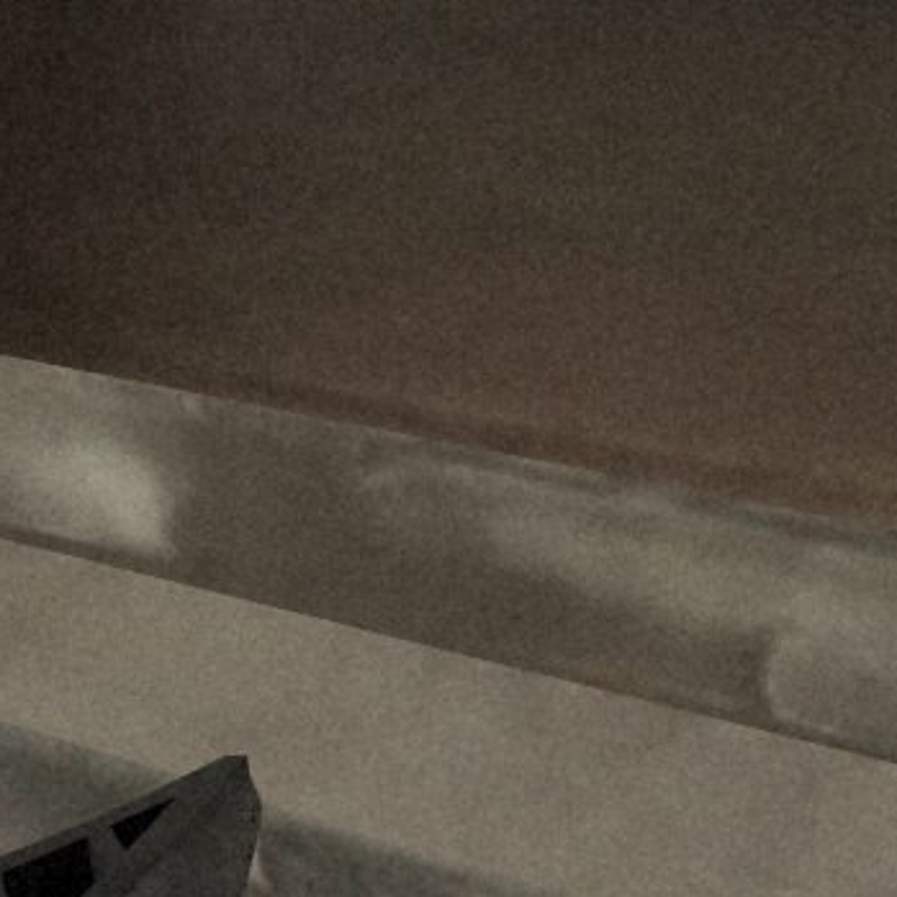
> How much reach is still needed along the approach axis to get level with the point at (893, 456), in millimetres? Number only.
66
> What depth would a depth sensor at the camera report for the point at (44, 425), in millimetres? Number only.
221
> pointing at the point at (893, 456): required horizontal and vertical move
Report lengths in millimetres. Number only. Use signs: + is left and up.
[-26, 7]
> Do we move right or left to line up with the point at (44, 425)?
left
